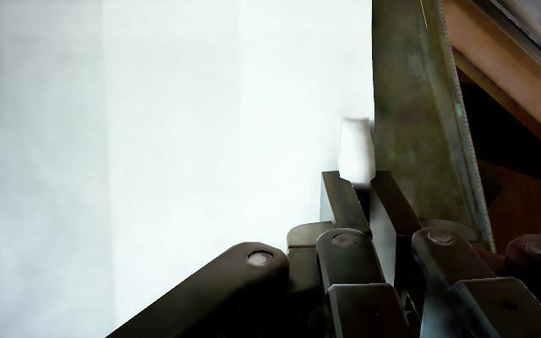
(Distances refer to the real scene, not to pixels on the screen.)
Question: How far from the point at (314,251) is the point at (363,228)?
Answer: 13 mm.

Question: What's the spatial distance between the point at (483,51) and the point at (239,291)?
Answer: 260 mm.

Question: Estimate the distance that separates the point at (193,89) and the point at (447,286).
Answer: 97 mm.

Question: Range to the point at (314,251)?
Answer: 134 mm.

Question: What's the z-distance of the point at (363,228) from the camera?
Answer: 137 mm.

